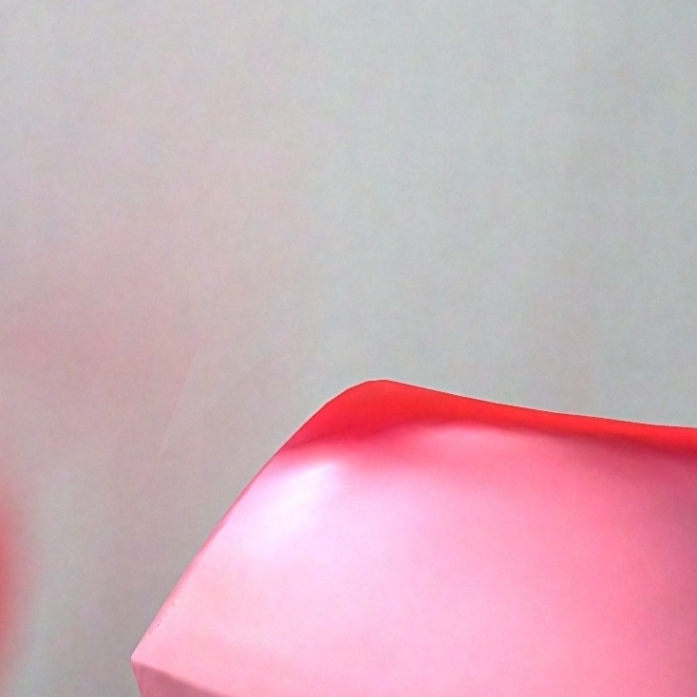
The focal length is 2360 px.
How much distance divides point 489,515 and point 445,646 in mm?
52

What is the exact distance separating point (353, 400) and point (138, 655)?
13.9 centimetres

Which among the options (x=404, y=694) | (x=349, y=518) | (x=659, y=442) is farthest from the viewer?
(x=659, y=442)

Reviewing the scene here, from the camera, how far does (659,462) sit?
0.604m

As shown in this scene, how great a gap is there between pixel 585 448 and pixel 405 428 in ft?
0.156

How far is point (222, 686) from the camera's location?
0.519 meters

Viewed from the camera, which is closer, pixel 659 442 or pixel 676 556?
pixel 676 556

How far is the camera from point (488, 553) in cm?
56.1

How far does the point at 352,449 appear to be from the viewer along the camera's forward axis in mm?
601

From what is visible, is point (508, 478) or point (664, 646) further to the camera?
point (508, 478)

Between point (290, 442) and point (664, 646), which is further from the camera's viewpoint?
point (290, 442)

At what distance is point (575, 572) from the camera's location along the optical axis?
22.02 inches

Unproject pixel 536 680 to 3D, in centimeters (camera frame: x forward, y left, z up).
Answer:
(52.9, -4.2, -7.5)

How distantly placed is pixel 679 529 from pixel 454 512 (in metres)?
0.056

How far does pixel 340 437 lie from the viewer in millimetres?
608

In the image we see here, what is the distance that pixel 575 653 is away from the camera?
53.8cm

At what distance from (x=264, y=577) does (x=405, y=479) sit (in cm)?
6.1

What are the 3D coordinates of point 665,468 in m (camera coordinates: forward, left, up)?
(0.601, -0.081, -0.031)

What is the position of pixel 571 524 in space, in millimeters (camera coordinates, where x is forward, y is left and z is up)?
(574, -54, -43)

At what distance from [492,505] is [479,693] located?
0.068 meters

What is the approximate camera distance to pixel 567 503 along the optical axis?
58.2 cm

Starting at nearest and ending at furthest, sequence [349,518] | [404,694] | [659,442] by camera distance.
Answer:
[404,694] → [349,518] → [659,442]

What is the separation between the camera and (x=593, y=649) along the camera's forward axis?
54.0 cm
